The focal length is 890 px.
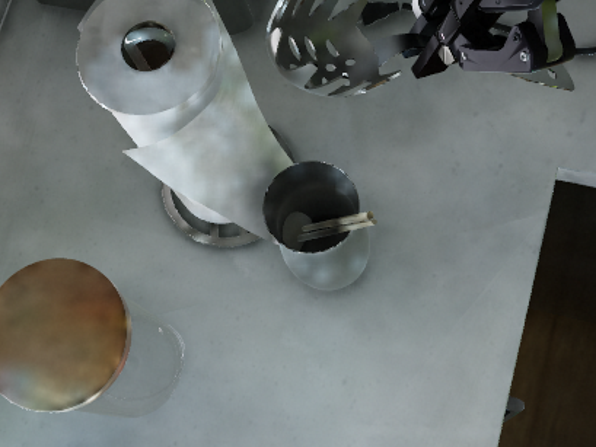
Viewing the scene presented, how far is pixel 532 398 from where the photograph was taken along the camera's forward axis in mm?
1704

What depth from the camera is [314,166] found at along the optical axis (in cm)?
75.3

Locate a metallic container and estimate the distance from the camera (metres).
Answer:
(306, 187), 0.796 metres

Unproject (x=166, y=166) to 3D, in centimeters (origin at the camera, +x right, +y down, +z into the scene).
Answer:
(-10.1, -4.4, 67.8)

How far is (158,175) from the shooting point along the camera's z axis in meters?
0.687

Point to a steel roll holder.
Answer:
(168,203)

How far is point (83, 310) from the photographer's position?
68.4 cm

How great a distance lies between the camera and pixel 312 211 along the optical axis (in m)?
0.882

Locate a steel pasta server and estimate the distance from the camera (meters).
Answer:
[292, 25], 0.463 meters

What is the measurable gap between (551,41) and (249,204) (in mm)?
395

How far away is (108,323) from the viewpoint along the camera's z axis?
2.227 ft

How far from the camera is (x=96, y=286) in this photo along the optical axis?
688 millimetres

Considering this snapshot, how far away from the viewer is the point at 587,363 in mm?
1709

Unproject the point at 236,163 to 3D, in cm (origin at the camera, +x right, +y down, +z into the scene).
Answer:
(-5.0, -4.8, 72.0)

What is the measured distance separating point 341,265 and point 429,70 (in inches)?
12.07
